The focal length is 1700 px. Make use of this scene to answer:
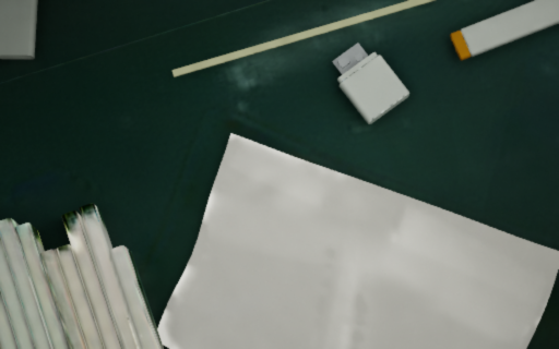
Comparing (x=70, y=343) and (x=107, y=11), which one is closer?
(x=70, y=343)

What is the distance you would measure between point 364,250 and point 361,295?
0.04 meters

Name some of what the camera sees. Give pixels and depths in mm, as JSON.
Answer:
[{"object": "flat white bar", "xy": [537, 10], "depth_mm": 1351}, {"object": "small white plastic block", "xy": [357, 84], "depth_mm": 1343}, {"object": "long thin strip", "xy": [234, 56], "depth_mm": 1364}]

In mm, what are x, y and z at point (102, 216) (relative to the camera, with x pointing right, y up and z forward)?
(-139, -33, 1339)

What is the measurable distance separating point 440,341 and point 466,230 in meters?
0.09

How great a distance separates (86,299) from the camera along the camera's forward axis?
4.238 feet

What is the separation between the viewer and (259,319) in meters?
1.32

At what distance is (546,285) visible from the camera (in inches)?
51.56

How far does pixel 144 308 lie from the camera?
4.224ft

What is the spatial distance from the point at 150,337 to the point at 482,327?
9.99 inches

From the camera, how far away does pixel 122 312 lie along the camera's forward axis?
4.220 ft

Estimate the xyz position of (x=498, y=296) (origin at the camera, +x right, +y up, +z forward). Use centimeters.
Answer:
(16.8, -9.4, 131.0)

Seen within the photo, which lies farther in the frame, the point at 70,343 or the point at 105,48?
the point at 105,48

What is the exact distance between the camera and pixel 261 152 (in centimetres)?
134.4

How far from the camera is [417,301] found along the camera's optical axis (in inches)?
51.67

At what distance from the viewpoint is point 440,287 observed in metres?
1.31

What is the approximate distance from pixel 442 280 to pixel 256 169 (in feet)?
0.56
